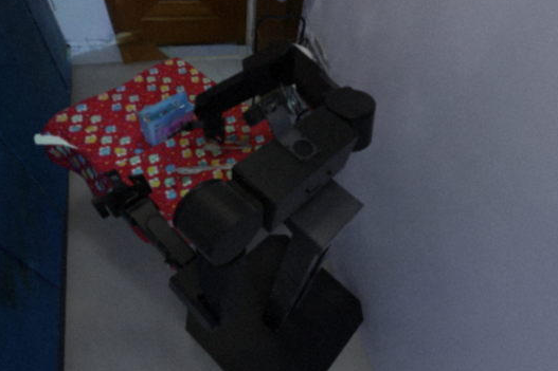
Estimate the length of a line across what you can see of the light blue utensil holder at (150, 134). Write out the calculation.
True size ~ 13.3 cm
Edges: (159, 101), (175, 135)
Size in pixels = sqrt((175 - 159)**2 + (135 - 101)**2) = 38 px
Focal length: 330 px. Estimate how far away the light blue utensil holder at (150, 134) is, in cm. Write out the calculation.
Depth = focal length * true size / size in pixels = 330 * 13.3 / 38 = 115.5 cm
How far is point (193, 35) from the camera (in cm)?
243.8
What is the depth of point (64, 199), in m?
1.686
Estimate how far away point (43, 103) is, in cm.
164.5
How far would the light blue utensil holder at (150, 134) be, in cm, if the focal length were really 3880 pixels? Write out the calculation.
Depth = focal length * true size / size in pixels = 3880 * 13.3 / 38 = 1358.0 cm
